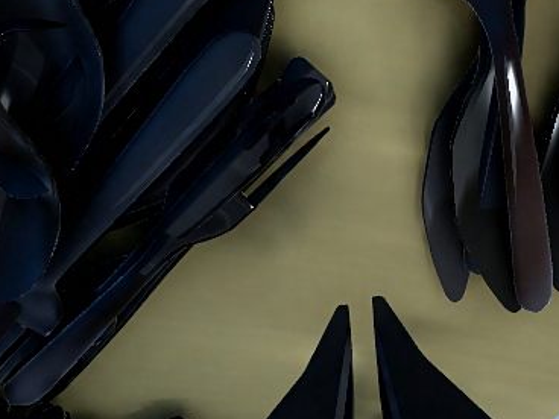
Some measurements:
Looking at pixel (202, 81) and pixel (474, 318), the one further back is pixel (474, 318).
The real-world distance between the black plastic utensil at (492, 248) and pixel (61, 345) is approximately 0.136 meters.
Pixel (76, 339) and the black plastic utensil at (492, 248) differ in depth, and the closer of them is the black plastic utensil at (492, 248).
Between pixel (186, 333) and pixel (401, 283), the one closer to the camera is pixel (401, 283).
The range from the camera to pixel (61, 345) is 0.138 meters.
